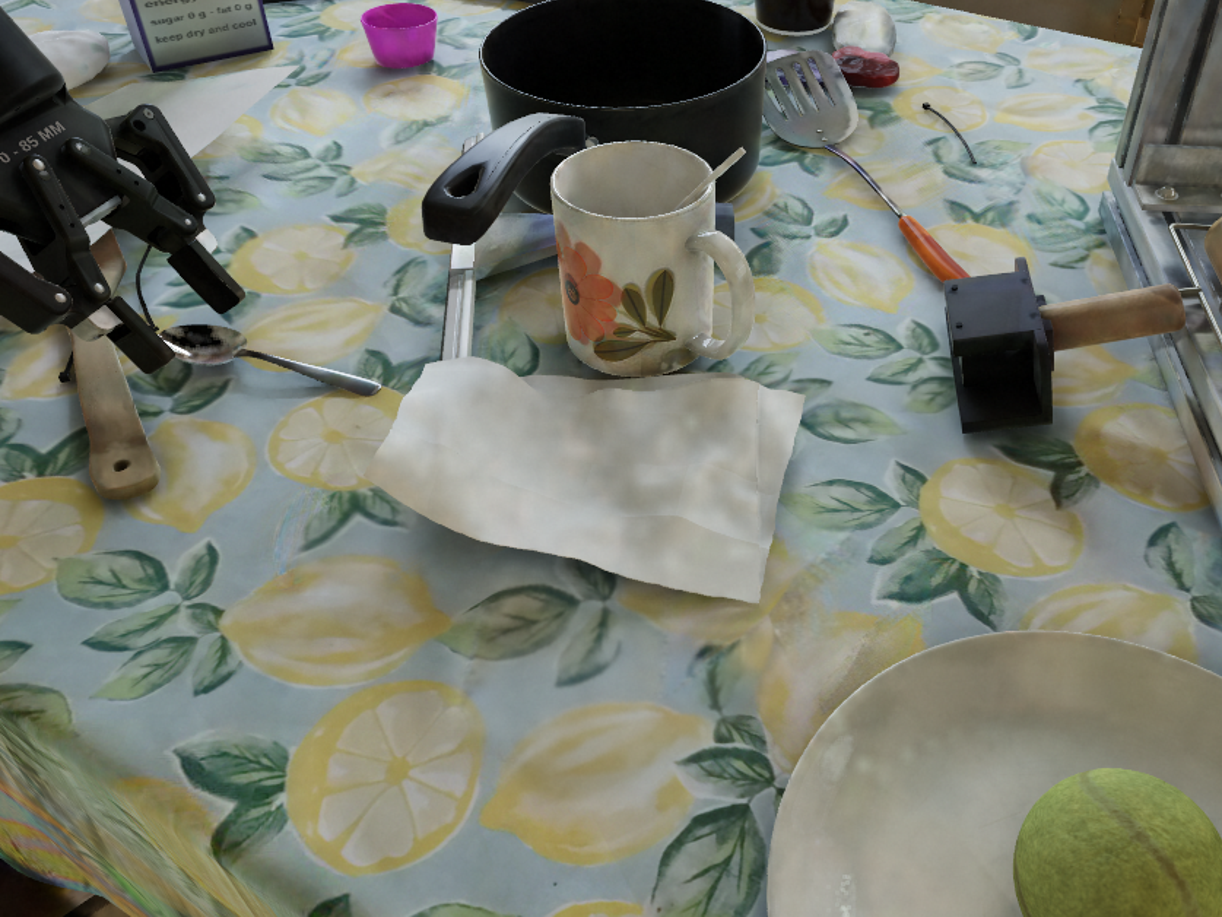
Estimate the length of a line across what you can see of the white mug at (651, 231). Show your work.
Real size ≈ 12.4 cm
Edges: (641, 141), (667, 372)
Size in pixels = √((667 - 641)² + (372 - 141)²) = 232 px
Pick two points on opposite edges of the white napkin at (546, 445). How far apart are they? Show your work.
Real size ≈ 17.9 cm
Edges: (397, 411), (777, 498)
Size in pixels = √((777 - 397)² + (498 - 411)²) = 390 px
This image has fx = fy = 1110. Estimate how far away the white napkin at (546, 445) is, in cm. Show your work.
Depth = focal length × real size / size in pixels = 1110 × 17.9 / 390 = 50.9 cm
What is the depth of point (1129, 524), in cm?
52.4
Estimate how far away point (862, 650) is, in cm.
46.5
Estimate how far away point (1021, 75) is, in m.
0.91
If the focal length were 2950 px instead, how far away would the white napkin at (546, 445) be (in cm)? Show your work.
Depth = focal length × real size / size in pixels = 2950 × 17.9 / 390 = 135.4 cm
